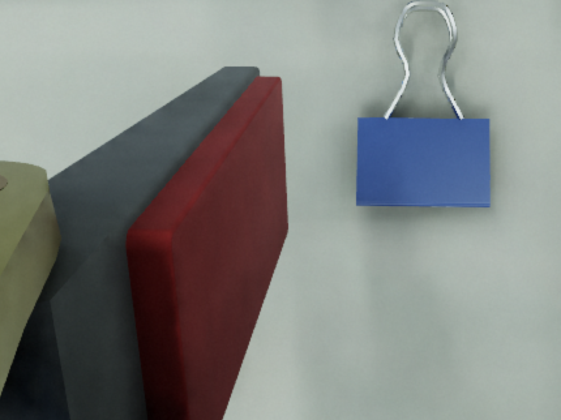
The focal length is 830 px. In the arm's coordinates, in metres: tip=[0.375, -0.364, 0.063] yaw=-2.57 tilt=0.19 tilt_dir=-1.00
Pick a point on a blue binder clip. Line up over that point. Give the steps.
Blue binder clip: at (433, 165)
Going straight down, the gripper lands at: (421, 128)
Error right in the image: about 0.002 m
Error up in the image: about -0.007 m
Image right, in the arm's axes = (cos(yaw), sin(yaw)) = (cos(-2.57), sin(-2.57)) = (-0.841, -0.541)
Image up, in the arm's axes = (-sin(yaw), cos(yaw)) = (0.541, -0.841)
Move = error right * image right + error up * image up = 0.002 * (-0.841, -0.541) + (-0.007) * (0.541, -0.841) = (-0.005, 0.005) m
Target = tip + move = (0.375, -0.364) + (-0.005, 0.005) = (0.370, -0.359) m
Distance to move = sqrt((-0.005)^2 + 0.005^2) = 0.007 m
Lined up before the move (within 0.02 m)? 0.007 < 0.02, so yes
